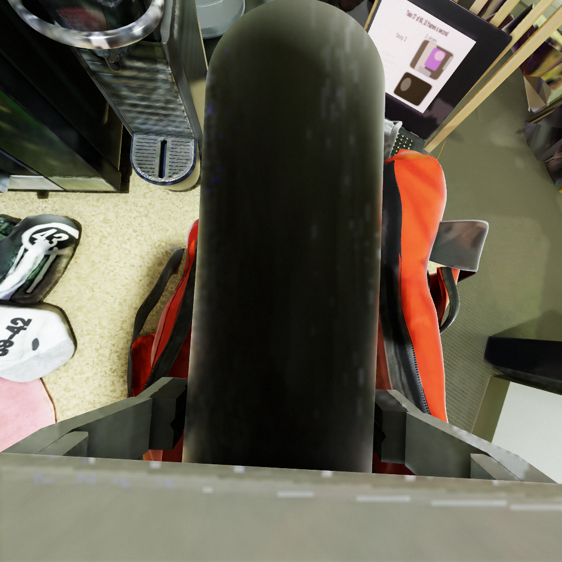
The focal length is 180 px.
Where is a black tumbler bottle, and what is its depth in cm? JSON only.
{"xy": [313, 217], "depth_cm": 4.4}
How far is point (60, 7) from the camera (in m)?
0.140
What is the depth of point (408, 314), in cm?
13.9
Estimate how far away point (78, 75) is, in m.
0.223
